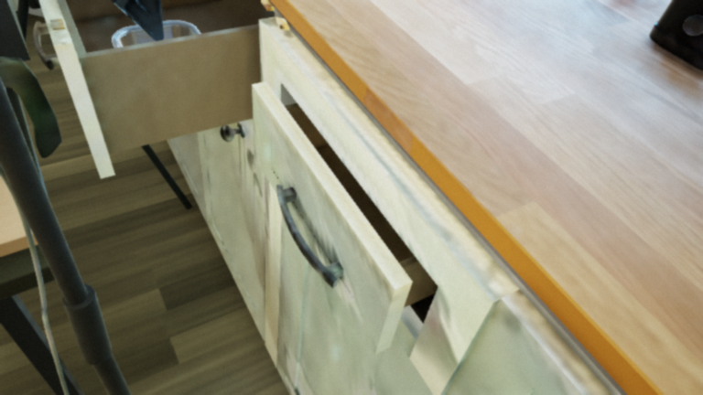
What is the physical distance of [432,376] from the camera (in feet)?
1.616

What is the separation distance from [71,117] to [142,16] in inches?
47.58

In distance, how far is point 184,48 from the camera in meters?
0.622

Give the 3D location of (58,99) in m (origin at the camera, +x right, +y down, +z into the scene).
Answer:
(-1.055, -0.354, 1.827)

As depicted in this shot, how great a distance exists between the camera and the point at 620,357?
316mm

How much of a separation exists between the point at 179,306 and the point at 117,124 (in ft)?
2.557

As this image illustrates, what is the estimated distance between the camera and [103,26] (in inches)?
33.86

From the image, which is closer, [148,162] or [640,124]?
[640,124]

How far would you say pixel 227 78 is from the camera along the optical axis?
2.240 feet

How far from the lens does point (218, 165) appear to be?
110.3 cm

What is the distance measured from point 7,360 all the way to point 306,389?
2.381ft

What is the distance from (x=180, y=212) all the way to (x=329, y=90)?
3.706 ft

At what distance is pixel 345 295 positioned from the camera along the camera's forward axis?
52.9 cm

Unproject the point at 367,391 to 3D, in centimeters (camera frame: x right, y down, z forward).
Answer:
(2.2, 26.5, 69.3)

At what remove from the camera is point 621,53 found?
1.917 ft

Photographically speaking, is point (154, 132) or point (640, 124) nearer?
point (640, 124)

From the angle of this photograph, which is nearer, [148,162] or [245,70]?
[245,70]
